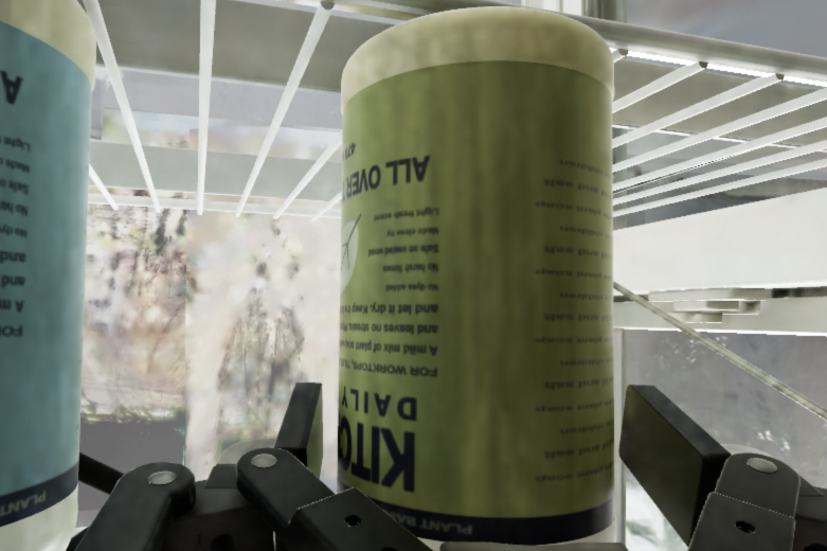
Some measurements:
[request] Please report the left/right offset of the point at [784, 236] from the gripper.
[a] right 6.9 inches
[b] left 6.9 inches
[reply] [a]
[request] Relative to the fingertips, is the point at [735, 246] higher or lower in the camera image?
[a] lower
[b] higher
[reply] [b]
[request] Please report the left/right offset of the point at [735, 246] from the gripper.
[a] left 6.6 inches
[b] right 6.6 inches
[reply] [b]
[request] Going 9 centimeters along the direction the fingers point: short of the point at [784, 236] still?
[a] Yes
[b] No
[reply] [a]
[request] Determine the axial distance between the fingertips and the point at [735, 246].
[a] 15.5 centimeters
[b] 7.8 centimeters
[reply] [a]
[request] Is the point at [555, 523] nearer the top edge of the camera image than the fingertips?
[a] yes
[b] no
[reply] [b]
